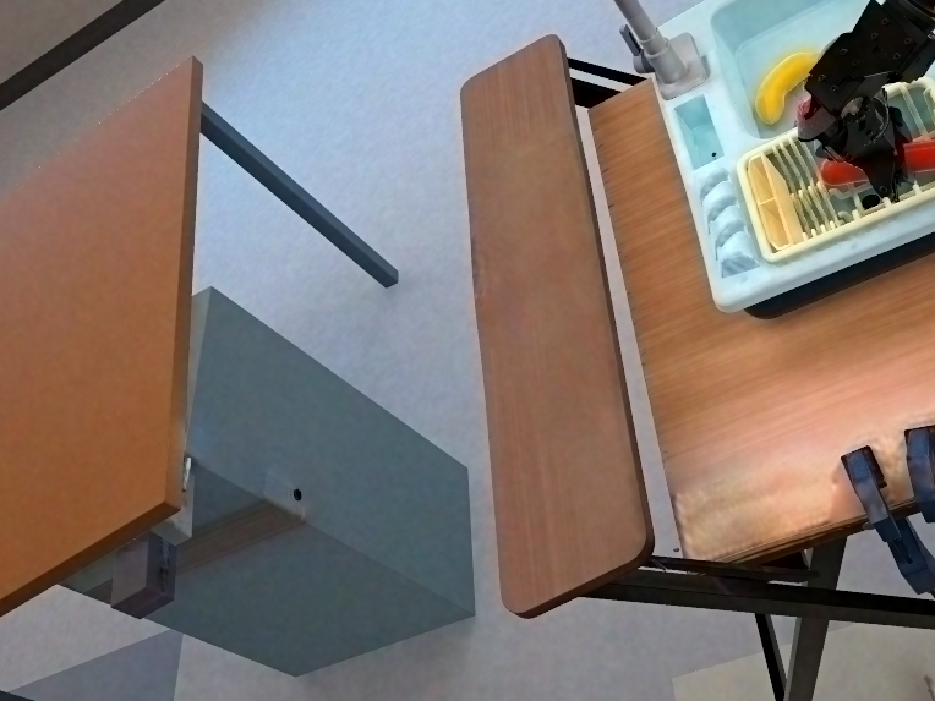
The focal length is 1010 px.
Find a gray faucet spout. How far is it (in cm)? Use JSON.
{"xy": [662, 58], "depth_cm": 99.2}
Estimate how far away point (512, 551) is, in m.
0.80
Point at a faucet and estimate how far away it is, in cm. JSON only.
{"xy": [692, 63], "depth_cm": 101.9}
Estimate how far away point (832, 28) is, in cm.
103.5
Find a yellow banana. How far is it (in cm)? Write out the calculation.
Location: (770, 109)
Edge pixels: (759, 116), (803, 52)
Apparent span = √((803 − 759)² + (116 − 52)²) = 78 px
Actual span ≈ 8.0 cm
Distance from the camera = focal length × actual span ÷ apparent span = 1010 × 8.0 ÷ 78 = 103.6 cm
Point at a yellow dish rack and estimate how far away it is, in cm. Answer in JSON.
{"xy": [781, 231], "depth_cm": 87.5}
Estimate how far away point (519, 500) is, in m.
0.82
